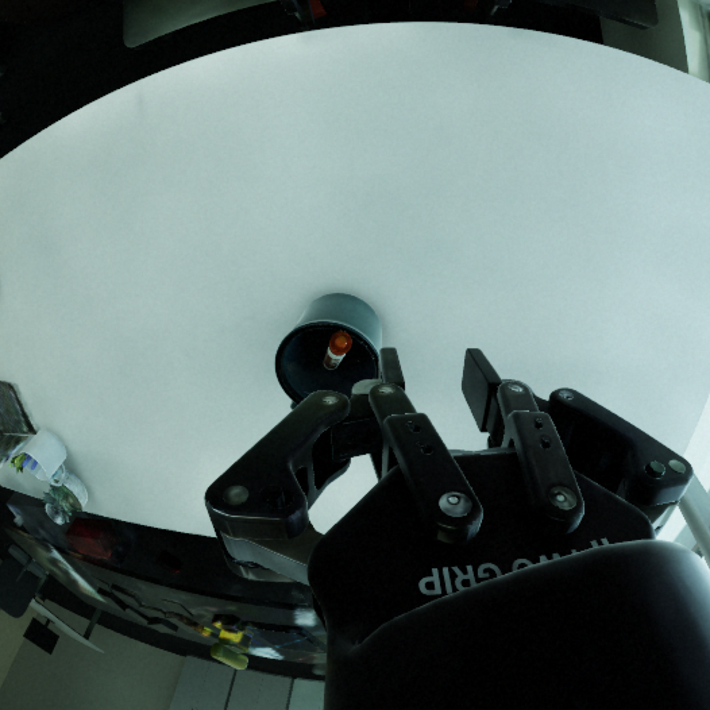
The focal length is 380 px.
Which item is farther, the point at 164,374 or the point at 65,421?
the point at 65,421

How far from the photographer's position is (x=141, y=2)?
0.786ft

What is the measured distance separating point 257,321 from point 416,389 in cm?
21.3

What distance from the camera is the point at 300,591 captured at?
3.544 ft

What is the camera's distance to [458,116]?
1.015 feet

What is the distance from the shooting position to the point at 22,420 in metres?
0.589

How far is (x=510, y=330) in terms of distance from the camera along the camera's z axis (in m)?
0.412

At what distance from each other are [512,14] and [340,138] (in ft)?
3.586

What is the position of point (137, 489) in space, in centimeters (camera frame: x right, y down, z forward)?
(-44.9, 27.2, 64.7)

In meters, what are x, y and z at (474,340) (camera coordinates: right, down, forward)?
(0.140, -0.017, 0.424)

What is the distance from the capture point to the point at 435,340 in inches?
16.91

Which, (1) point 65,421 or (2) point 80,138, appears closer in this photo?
(2) point 80,138

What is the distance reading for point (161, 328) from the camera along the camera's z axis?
0.458 m

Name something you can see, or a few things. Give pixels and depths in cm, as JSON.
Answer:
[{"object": "white mug", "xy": [47, 446], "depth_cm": 57.8}, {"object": "planter", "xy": [56, 496], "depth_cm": 60.7}]

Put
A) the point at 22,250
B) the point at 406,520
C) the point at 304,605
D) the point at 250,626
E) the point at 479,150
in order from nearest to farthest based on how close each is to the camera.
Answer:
the point at 406,520, the point at 479,150, the point at 22,250, the point at 304,605, the point at 250,626

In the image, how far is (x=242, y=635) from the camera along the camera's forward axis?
109.2cm

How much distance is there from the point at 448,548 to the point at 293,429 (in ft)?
0.173

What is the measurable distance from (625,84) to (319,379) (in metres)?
0.488
